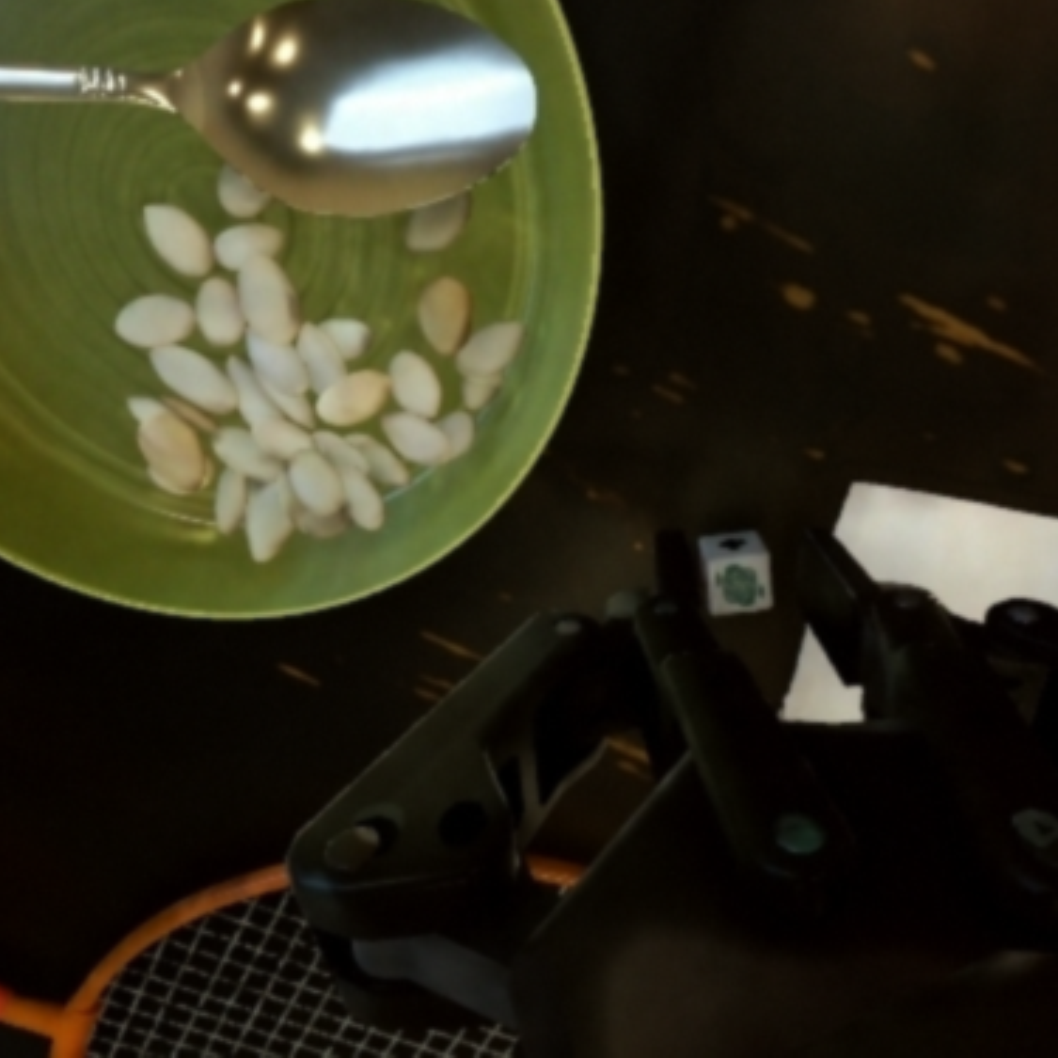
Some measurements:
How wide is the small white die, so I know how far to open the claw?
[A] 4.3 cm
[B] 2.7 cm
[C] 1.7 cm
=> [C] 1.7 cm
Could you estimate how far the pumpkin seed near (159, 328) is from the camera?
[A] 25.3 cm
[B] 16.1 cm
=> [B] 16.1 cm
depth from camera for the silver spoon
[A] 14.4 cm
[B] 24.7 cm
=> [A] 14.4 cm
